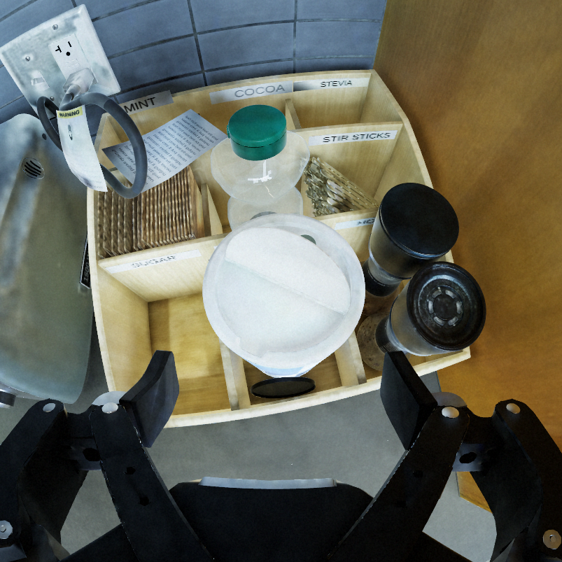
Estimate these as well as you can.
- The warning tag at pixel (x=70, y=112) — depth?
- The warning tag at pixel (x=70, y=112) sits about 16.0 centimetres away.
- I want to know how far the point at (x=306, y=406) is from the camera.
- The depth is 22.1 centimetres.
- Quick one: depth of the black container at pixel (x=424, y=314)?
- Looks like 17.9 centimetres.
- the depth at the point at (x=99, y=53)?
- About 21.1 centimetres.
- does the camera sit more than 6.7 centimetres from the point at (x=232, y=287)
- yes
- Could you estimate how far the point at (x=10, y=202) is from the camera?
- Somewhere near 18.2 centimetres.
